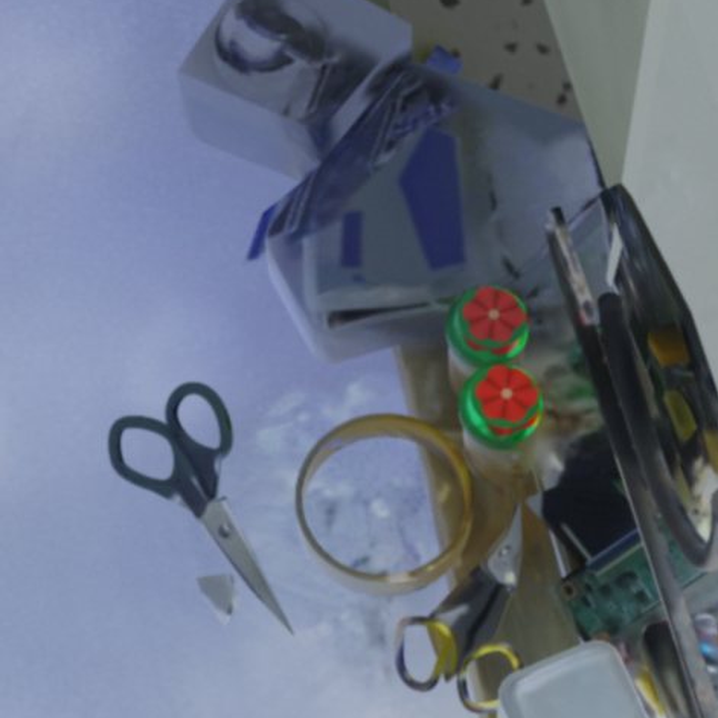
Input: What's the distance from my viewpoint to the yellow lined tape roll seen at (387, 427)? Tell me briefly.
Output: That's 148 centimeters.
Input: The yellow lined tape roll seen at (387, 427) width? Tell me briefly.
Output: Maybe 8 centimeters.
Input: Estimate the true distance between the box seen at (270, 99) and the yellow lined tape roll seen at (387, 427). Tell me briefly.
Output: Approximately 17 centimeters.
